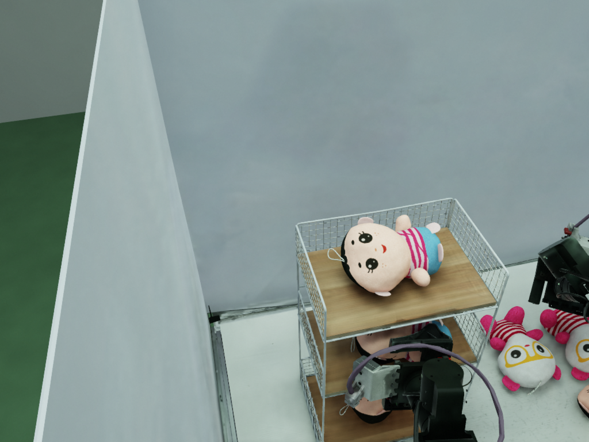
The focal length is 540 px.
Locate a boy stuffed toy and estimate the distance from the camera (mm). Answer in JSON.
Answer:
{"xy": [410, 248], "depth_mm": 897}

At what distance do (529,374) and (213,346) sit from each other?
2.490ft

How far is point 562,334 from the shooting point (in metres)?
1.275

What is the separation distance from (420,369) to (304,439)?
0.418 m

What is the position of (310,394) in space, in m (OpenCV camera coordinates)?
(0.033, 0.367, 1.148)

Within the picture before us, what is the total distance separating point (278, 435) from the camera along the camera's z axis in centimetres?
117.3

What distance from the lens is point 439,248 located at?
0.893m

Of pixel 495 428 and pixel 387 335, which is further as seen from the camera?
pixel 495 428

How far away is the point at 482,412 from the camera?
119.7cm

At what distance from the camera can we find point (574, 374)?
1.242 metres

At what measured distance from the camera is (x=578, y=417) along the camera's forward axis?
1181mm

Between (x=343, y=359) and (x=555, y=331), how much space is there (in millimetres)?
617

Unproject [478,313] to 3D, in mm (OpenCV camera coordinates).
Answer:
(474, 238, 1400)

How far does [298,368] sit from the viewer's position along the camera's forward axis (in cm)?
129.6

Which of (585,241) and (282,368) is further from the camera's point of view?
(282,368)

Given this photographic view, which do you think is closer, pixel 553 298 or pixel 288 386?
pixel 553 298

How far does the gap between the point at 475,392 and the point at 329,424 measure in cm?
34.6

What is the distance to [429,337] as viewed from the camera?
35.86 inches
